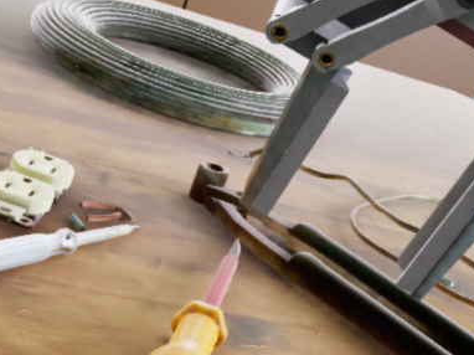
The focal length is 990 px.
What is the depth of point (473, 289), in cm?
66.7
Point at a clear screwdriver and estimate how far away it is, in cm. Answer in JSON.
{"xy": [29, 247], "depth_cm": 47.1}
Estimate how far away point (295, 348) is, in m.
0.499
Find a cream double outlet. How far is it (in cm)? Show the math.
Pixel: (13, 185)
Edge pixels: (3, 171), (50, 212)
Apparent size = √((50 - 3)² + (212 - 171)²) = 62 px
Real size ≈ 3.2 cm
Depth = focal length · real size / apparent size = 990 · 3.2 / 62 = 51.1 cm
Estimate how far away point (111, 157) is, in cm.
64.8
